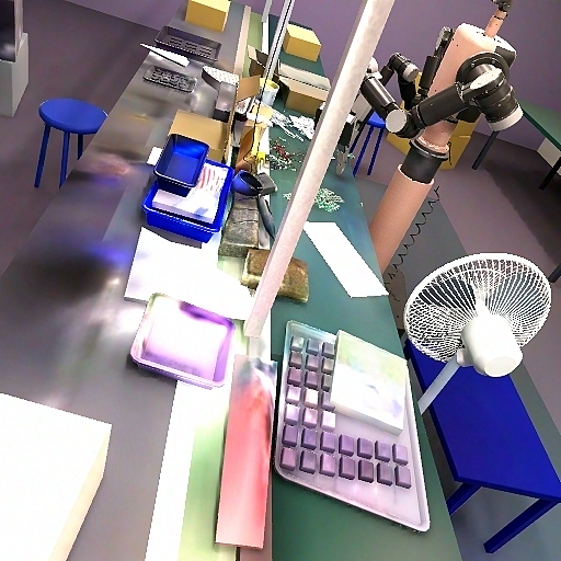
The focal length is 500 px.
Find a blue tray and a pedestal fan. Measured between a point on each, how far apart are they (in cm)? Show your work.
Blue tray: at (175, 170), depth ≈ 157.6 cm
Pedestal fan: at (502, 350), depth ≈ 129.1 cm
Difference in the image plane ≈ 103.6 cm
Depth difference = 157.6 - 129.1 = 28.5 cm
Distance = √(difference in the image plane² + depth difference²) = √(103.6² + 28.5²) = 107.4 cm
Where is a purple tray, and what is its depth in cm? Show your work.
Position in the image: (168, 350)
Opposite edges: (139, 325), (230, 359)
Size in the image = √((230 - 139)² + (359 - 325)²) = 97 px
Real size ≈ 21.1 cm
Depth = focal length · real size / size in the image = 500 · 21.1 / 97 = 108.8 cm
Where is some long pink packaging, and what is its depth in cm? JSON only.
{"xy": [238, 519], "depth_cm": 87.1}
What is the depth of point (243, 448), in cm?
95.4
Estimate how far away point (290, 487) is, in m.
0.972
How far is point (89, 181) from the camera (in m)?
1.541
